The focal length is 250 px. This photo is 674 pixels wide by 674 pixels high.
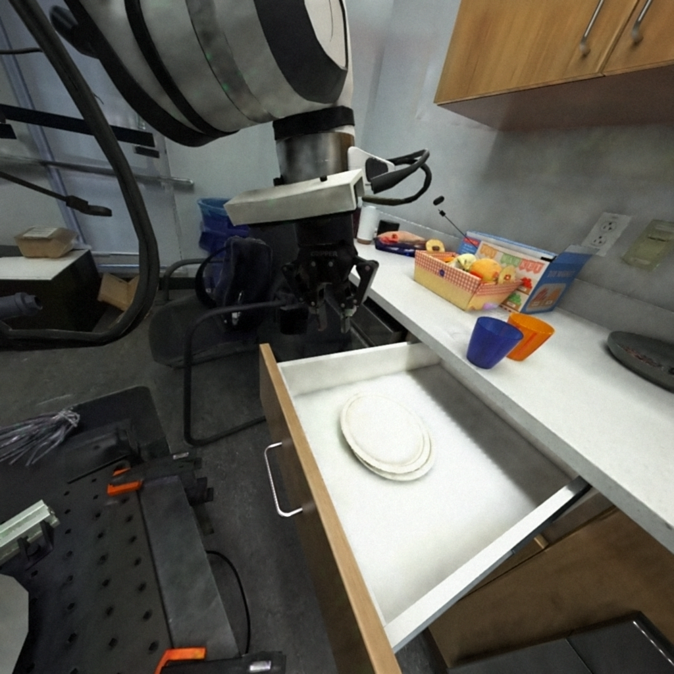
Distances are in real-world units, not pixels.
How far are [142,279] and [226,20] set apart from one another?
0.537 feet

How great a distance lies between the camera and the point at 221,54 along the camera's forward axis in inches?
6.36

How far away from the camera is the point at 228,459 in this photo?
1121mm

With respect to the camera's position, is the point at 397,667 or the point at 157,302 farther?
the point at 157,302

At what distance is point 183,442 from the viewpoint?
1.151 m

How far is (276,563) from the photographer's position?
2.806ft

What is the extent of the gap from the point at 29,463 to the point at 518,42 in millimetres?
1207

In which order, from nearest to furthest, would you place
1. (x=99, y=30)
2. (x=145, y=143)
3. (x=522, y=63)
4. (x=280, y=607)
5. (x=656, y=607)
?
(x=99, y=30) → (x=656, y=607) → (x=145, y=143) → (x=522, y=63) → (x=280, y=607)

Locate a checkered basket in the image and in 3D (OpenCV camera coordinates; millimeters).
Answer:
(429,264), at (285, -222, 765)

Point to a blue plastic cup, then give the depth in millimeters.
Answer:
(493, 339), 426 millimeters

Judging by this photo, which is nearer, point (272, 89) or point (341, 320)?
point (272, 89)

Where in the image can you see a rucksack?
(234, 287)

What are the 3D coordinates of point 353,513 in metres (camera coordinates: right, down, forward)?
(0.025, 0.269, 0.378)

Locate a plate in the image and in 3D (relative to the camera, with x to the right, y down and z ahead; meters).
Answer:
(366,412), at (0.061, 0.157, 0.517)

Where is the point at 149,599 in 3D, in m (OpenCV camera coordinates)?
(-0.188, 0.263, 0.248)

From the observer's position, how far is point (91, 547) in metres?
0.274

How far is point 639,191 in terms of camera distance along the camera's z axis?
67.4cm

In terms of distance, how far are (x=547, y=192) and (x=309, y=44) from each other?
1056 millimetres

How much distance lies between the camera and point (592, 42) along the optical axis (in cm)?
46.9

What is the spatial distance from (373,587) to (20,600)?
1.130 ft

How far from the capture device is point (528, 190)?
89.9 centimetres
